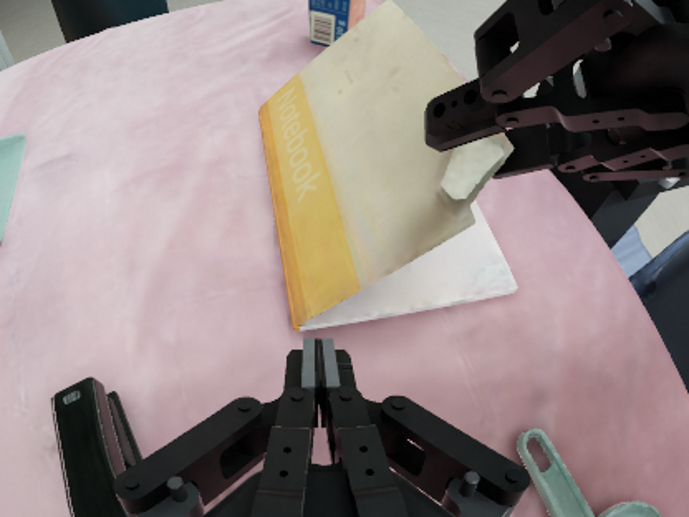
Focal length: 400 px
> Is the spot at (x=371, y=431) set back farther from the camera than the thin booklet @ (x=348, y=133)?
no
> Depth-wise, which is further back, the spot at (x=90, y=449) or the spot at (x=607, y=111)?
spot at (x=90, y=449)
> From the camera's point of view, how much farther is the spot at (x=431, y=130) than the spot at (x=505, y=53)? I need it in cm. Digits only.
4.5
> Nearer to camera: the spot at (x=452, y=247), or the spot at (x=620, y=113)?
spot at (x=620, y=113)
